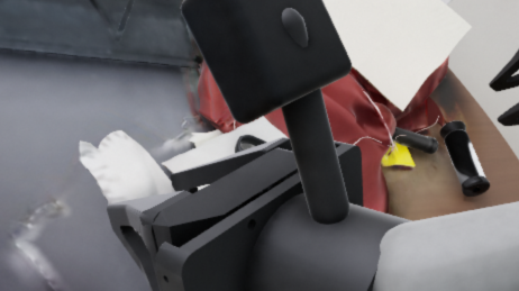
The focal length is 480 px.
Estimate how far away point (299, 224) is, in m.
0.163
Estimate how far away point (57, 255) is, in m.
0.274
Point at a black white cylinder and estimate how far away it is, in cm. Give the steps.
Location: (461, 153)
Opposite edges: (448, 122), (479, 195)
Apparent span = sqrt((479 - 448)**2 + (195 - 122)**2) = 79 px
Real span ~ 8.6 cm
Distance = focal length * real span / apparent span = 480 * 8.6 / 79 = 52.3 cm
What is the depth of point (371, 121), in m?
0.435
